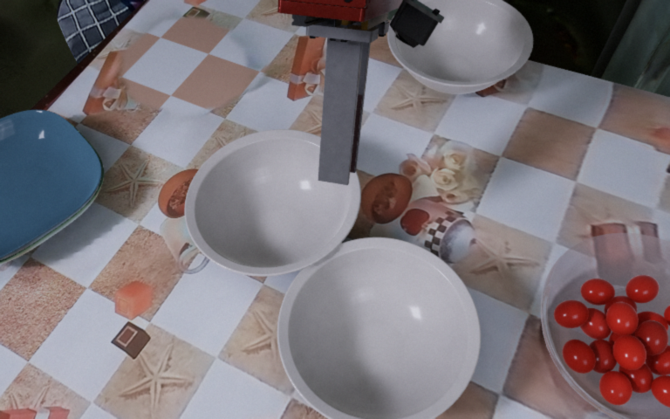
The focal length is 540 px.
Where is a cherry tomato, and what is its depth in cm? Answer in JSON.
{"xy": [593, 289], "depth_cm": 38.3}
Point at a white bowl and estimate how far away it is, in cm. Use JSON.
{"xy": [396, 318], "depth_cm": 40.5}
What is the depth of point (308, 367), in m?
0.37
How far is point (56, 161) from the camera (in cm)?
50.1
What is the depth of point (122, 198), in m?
0.48
